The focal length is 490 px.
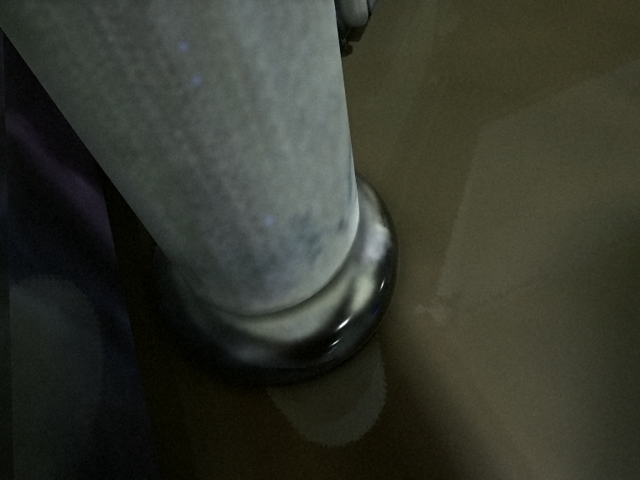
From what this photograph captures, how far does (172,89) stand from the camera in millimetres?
151

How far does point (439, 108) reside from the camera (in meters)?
0.387

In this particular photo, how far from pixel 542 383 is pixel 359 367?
0.093 meters

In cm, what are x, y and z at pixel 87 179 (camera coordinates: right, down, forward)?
(-18.5, -4.8, 37.7)

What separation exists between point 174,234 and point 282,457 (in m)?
0.131

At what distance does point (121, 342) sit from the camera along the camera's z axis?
293 mm

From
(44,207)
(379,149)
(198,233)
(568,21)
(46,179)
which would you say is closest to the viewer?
(198,233)

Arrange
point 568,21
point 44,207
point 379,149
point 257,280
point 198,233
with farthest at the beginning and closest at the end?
point 568,21 > point 379,149 > point 44,207 > point 257,280 > point 198,233

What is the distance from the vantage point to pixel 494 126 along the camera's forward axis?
368 mm

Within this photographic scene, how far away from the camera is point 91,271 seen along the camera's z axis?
1.000 feet

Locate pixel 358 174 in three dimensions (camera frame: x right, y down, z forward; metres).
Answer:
(0.026, -0.045, 0.342)

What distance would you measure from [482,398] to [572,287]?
0.085 metres

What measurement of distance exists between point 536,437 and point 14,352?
0.810 feet

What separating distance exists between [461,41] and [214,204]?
32.5cm

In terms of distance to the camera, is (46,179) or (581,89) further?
(581,89)

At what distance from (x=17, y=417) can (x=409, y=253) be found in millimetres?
228

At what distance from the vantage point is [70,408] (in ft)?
0.720

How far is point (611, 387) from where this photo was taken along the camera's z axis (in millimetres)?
255

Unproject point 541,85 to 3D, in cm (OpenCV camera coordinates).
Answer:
(16.7, -11.8, 38.5)

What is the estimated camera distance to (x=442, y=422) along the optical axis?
0.838ft

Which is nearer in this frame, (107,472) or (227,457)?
(107,472)

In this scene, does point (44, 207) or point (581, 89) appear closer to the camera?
point (44, 207)

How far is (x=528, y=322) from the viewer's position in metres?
0.280
